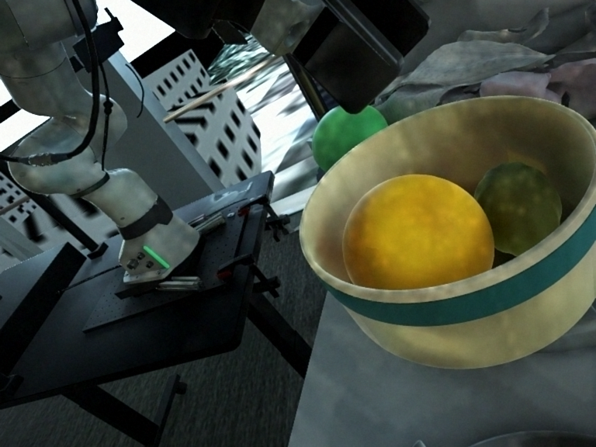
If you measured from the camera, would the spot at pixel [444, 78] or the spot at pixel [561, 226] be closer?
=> the spot at pixel [561, 226]
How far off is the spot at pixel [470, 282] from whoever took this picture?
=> approximately 4.8 inches
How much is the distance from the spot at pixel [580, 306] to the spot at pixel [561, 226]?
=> approximately 1.7 inches
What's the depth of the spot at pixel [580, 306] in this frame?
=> approximately 5.7 inches
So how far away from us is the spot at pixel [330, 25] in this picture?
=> approximately 4.6 inches
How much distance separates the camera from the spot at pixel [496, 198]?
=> approximately 6.7 inches
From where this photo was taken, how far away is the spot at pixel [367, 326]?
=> approximately 6.7 inches
